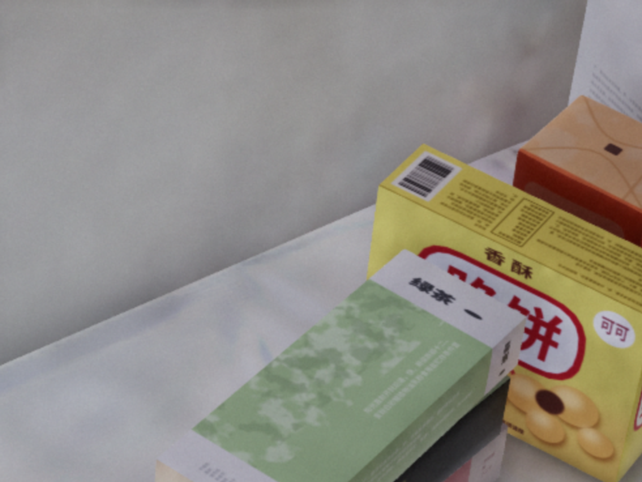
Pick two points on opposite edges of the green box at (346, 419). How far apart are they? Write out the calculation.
Actual span ~ 7.7 cm
Edges: (282, 351), (399, 475)
Span in the image = sqrt((399 - 282)**2 + (475 - 351)**2) = 170 px
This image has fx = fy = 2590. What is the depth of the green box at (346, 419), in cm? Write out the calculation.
Distance from the camera = focal length * actual span / span in the image = 2590 * 7.7 / 170 = 117.3 cm
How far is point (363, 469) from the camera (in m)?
1.131
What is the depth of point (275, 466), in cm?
112.3
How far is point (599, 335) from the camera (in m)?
1.237
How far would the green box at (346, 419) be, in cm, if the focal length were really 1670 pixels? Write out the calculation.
Distance from the camera = focal length * actual span / span in the image = 1670 * 7.7 / 170 = 75.6 cm
